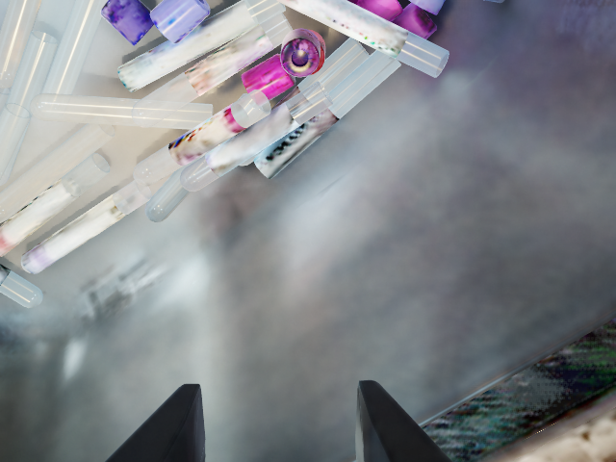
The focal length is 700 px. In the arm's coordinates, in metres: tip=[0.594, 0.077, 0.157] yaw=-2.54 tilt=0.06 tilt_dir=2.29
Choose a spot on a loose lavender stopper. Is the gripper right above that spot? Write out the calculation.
Loose lavender stopper: at (193, 12)
Spot straight below the gripper: (279, 43)
Error right in the picture ≈ -0.032 m
Error up in the picture ≈ 0.020 m
Picture right, in the arm's axes = (cos(yaw), sin(yaw)) = (cos(-2.54), sin(-2.54)) = (-0.824, -0.566)
Picture up, in the arm's axes = (-sin(yaw), cos(yaw)) = (0.566, -0.824)
Move = error right × picture right + error up × picture up = -0.032 × (-0.824, -0.566) + 0.020 × (0.566, -0.824) = (0.038, 0.002) m
Target = tip + move = (0.594, 0.077) + (0.038, 0.002) = (0.632, 0.079) m
Length of the move = √(0.038² + 0.002²) = 0.038 m
Lined up (within 0.02 m)? 0.038 ≥ 0.02, so no
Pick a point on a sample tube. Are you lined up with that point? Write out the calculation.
Sample tube: at (255, 11)
Spot straight below the gripper: (279, 43)
Error right in the picture ≈ -0.009 m
Error up in the picture ≈ 0.016 m
Picture right, in the arm's axes = (cos(yaw), sin(yaw)) = (cos(-2.54), sin(-2.54)) = (-0.824, -0.566)
Picture up, in the arm's axes = (-sin(yaw), cos(yaw)) = (0.566, -0.824)
Move = error right × picture right + error up × picture up = -0.009 × (-0.824, -0.566) + 0.016 × (0.566, -0.824) = (0.016, -0.008) m
Target = tip + move = (0.594, 0.077) + (0.016, -0.008) = (0.610, 0.069) m
Length of the move = √(0.016² + (-0.008)²) = 0.018 m
Lined up (within 0.02 m)? 0.018 < 0.02, so yes
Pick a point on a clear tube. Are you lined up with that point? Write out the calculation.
Clear tube: at (46, 47)
Spot straight below the gripper: (279, 43)
Error right in the picture ≈ -0.099 m
Error up in the picture ≈ 0.000 m
Picture right, in the arm's axes = (cos(yaw), sin(yaw)) = (cos(-2.54), sin(-2.54)) = (-0.824, -0.566)
Picture up, in the arm's axes = (-sin(yaw), cos(yaw)) = (0.566, -0.824)
Move = error right × picture right + error up × picture up = -0.099 × (-0.824, -0.566) + 0.000 × (0.566, -0.824) = (0.082, 0.056) m
Target = tip + move = (0.594, 0.077) + (0.082, 0.056) = (0.676, 0.133) m
Length of the move = √(0.082² + 0.056²) = 0.099 m
Lined up (within 0.02 m)? 0.099 ≥ 0.02, so no
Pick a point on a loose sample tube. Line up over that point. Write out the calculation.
Loose sample tube: at (277, 130)
Spot straight below the gripper: (279, 43)
Error right in the picture ≈ -0.002 m
Error up in the picture ≈ -0.030 m
Picture right, in the arm's axes = (cos(yaw), sin(yaw)) = (cos(-2.54), sin(-2.54)) = (-0.824, -0.566)
Picture up, in the arm's axes = (-sin(yaw), cos(yaw)) = (0.566, -0.824)
Move = error right × picture right + error up × picture up = -0.002 × (-0.824, -0.566) + (-0.030) × (0.566, -0.824) = (-0.015, 0.026) m
Target = tip + move = (0.594, 0.077) + (-0.015, 0.026) = (0.579, 0.103) m
Length of the move = √((-0.015)² + 0.026²) = 0.030 m
Lined up already (within 0.02 m)? 0.030 ≥ 0.02, so no
